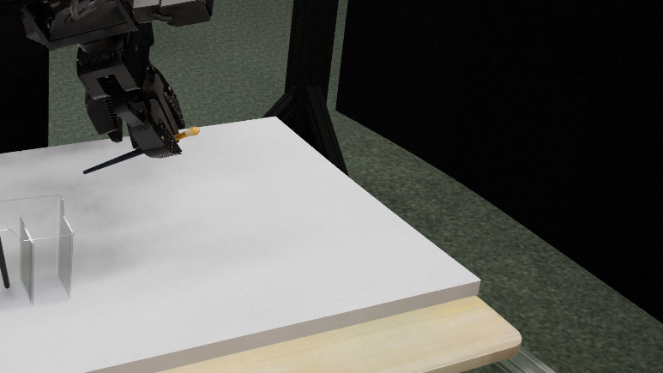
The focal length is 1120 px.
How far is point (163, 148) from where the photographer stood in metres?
1.181

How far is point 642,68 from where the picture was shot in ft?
8.056

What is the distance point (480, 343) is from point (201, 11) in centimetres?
49.1

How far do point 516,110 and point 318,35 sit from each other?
54.3cm

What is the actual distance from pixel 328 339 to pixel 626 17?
1.498 meters

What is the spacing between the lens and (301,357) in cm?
118.9

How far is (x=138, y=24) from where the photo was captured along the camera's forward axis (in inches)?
42.32

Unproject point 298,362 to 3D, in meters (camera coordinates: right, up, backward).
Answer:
(-0.034, -0.184, -1.181)

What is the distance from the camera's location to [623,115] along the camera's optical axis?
8.274 feet

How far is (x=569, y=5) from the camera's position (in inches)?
103.01

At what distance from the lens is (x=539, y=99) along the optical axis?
275.6cm

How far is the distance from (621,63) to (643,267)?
461 millimetres

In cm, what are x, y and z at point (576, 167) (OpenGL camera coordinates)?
(58.2, 4.5, -268.0)

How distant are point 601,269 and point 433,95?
0.707m

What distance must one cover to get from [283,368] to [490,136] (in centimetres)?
184.3

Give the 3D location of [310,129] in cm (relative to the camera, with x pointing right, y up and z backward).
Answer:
(-5.2, 14.4, -279.4)

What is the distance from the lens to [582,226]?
2.691m

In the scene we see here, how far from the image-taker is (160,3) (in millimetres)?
1050
